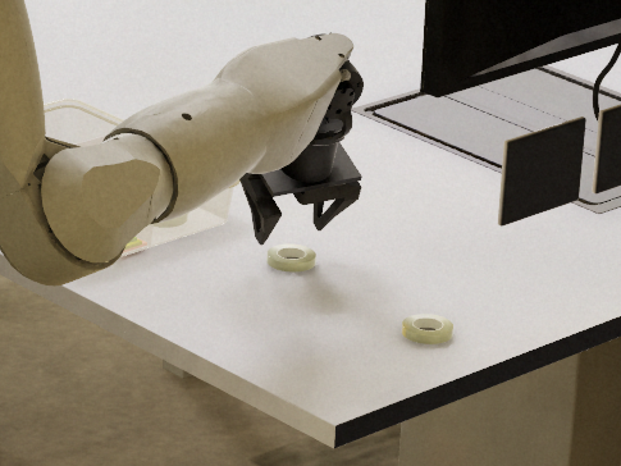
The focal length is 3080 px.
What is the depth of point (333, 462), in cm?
439.5
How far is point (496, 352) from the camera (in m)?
3.086
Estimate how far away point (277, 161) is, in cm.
300.4
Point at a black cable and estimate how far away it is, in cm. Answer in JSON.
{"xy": [613, 58], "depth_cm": 311.8}
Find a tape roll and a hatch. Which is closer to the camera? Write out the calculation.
Tape roll: at (293, 264), depth: about 323.3 cm
Hatch: at (441, 112), depth: about 369.5 cm
Depths: 323.3 < 369.5
Answer: tape roll
